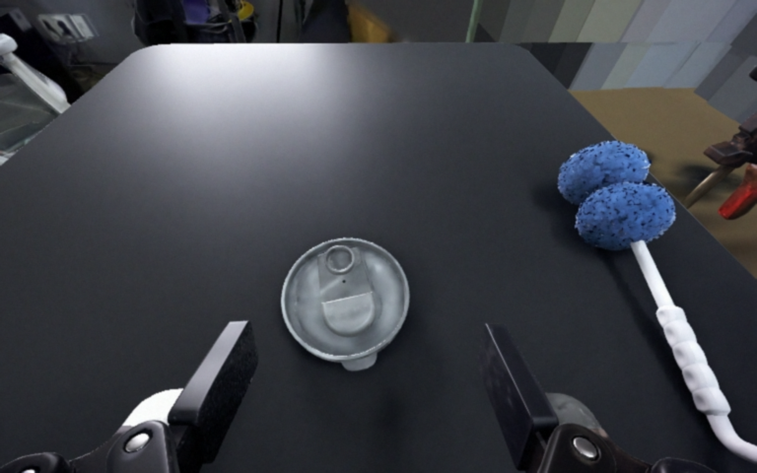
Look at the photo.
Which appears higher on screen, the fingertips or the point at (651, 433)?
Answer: the fingertips
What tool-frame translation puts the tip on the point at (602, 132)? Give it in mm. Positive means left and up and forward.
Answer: [-283, 44, 286]
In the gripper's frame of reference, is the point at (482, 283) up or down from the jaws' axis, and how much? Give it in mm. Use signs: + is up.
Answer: -47
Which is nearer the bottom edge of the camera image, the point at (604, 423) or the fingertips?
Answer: the point at (604, 423)
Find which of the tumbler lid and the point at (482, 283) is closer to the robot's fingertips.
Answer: tumbler lid
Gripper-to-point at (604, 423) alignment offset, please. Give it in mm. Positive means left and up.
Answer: [-136, -87]
